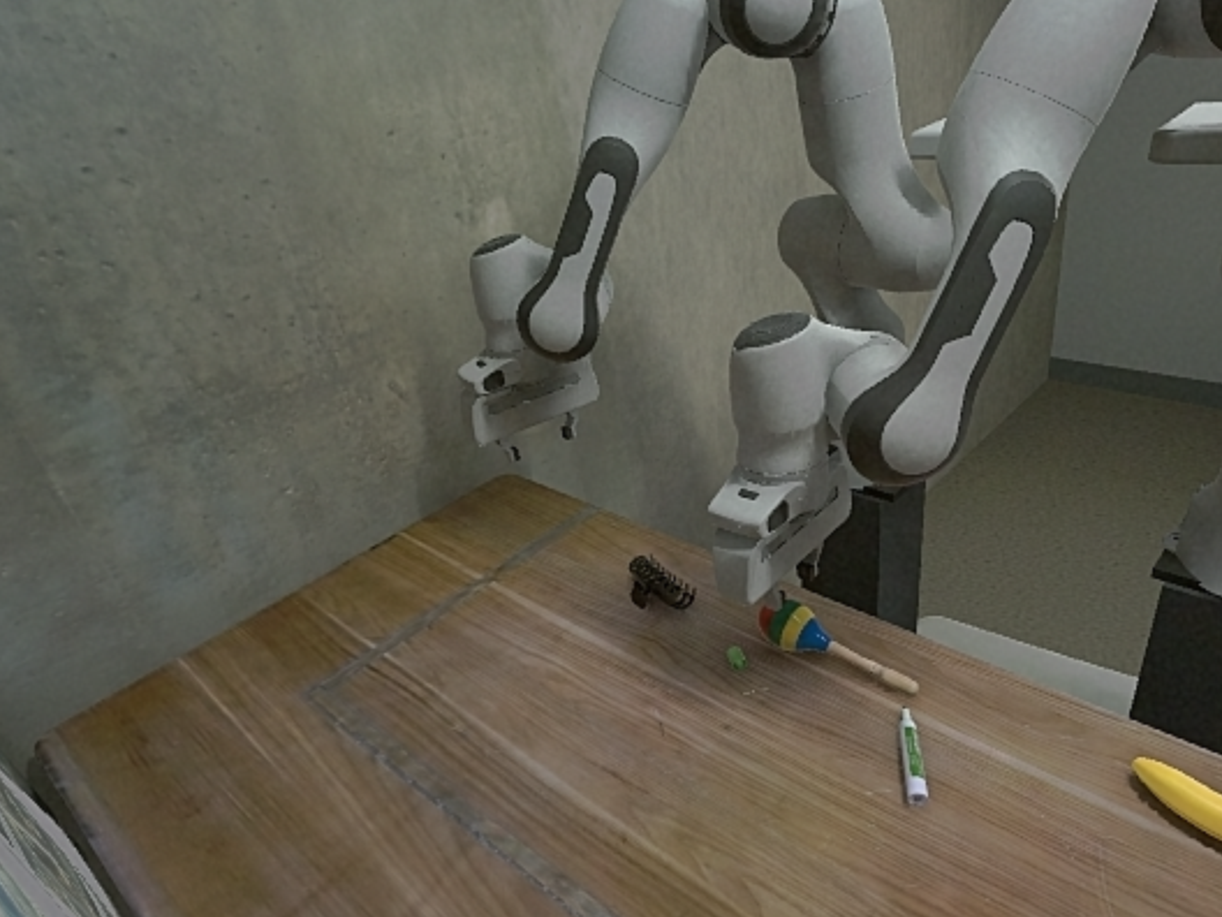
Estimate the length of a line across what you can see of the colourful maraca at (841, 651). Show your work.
Real size ≈ 18.8 cm
Endpoints: (759, 610), (918, 689)
Apparent size = √((918 - 759)² + (689 - 610)²) = 178 px
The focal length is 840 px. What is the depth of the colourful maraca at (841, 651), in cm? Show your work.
Distance = focal length · real size / apparent size = 840 · 18.8 / 178 = 88.7 cm
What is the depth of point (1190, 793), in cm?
70.2
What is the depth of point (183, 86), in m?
0.946
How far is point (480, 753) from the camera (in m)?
0.889
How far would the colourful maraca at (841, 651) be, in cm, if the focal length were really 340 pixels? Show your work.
Distance = focal length · real size / apparent size = 340 · 18.8 / 178 = 35.9 cm
